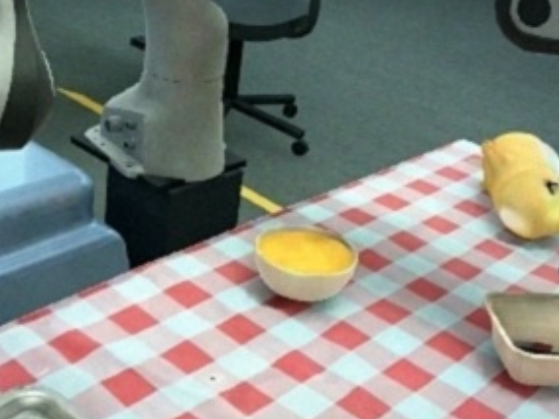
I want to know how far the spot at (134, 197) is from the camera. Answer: Approx. 133.6 cm
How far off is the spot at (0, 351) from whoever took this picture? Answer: Approx. 90.9 cm
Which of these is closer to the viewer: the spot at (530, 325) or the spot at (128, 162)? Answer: The spot at (530, 325)
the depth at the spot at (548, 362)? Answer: Approx. 96.3 cm
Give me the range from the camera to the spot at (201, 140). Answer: Approx. 129.8 cm
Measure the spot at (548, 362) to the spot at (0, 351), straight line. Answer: Approx. 53.8 cm
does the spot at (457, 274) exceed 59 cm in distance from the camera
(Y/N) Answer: Y
